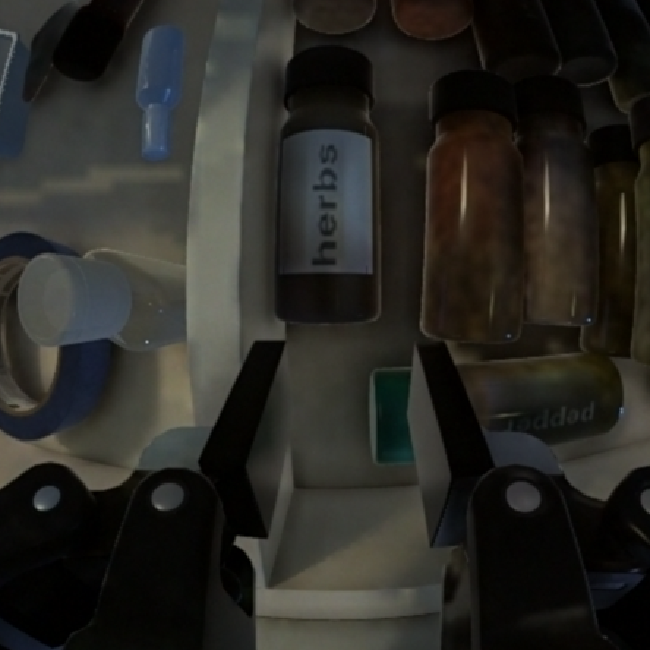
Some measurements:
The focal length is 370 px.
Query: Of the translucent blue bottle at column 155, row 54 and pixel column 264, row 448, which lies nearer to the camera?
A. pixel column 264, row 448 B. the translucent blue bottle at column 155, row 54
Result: A.
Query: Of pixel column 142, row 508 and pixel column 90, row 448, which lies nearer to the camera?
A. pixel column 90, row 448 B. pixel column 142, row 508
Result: B.
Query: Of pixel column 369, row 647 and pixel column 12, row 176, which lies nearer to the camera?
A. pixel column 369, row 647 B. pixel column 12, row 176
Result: A.
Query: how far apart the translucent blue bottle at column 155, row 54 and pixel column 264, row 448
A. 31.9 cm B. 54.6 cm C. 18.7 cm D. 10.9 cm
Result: C.
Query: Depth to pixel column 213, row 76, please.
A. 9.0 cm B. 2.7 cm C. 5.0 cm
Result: A.
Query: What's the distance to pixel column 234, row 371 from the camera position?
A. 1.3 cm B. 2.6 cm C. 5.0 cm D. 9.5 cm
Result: D.
